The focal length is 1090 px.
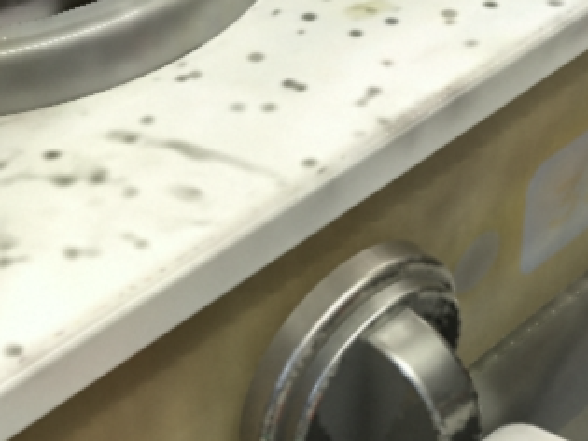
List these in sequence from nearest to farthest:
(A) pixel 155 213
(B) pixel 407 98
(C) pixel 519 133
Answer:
(A) pixel 155 213 → (B) pixel 407 98 → (C) pixel 519 133

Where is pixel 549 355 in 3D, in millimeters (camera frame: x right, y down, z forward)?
(69, 37, 308)

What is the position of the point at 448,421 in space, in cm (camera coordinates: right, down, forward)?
(2.7, 3.6, 19.9)

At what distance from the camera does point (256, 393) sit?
0.200m

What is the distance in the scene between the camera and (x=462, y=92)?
0.201m

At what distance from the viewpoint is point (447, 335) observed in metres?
0.224

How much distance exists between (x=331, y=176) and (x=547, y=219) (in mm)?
100

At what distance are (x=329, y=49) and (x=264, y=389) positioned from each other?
0.066 metres

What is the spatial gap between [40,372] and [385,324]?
0.237 ft

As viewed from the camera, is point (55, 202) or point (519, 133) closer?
point (55, 202)

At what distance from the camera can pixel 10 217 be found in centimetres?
17.6

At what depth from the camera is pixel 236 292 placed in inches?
7.42

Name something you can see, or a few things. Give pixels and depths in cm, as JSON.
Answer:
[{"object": "oven knob", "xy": [376, 415], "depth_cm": 21.1}]

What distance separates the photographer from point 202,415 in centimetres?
20.0

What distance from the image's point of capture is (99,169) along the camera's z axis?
0.185 m

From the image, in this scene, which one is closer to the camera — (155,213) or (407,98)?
(155,213)

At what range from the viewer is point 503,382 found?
29.5 cm

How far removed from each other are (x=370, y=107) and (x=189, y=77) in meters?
0.035
